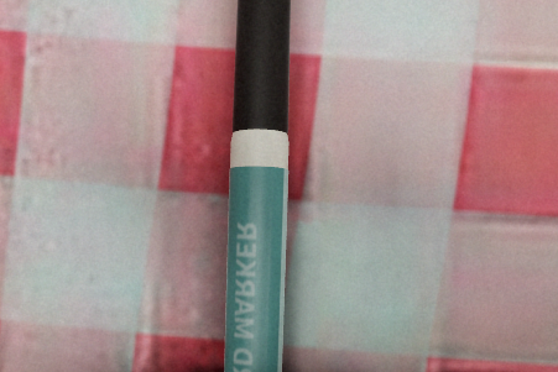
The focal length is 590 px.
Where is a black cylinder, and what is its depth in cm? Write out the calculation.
Location: (259, 5)
Edges: (235, 53), (289, 54)
Size in pixels = √((289 - 235)² + (54 - 53)²) = 54 px
Physical size ≈ 1.4 cm
Distance = focal length × physical size / size in pixels = 590 × 1.4 / 54 = 15.3 cm
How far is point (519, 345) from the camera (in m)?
0.17
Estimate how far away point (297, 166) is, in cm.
16.4
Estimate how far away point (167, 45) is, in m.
0.16
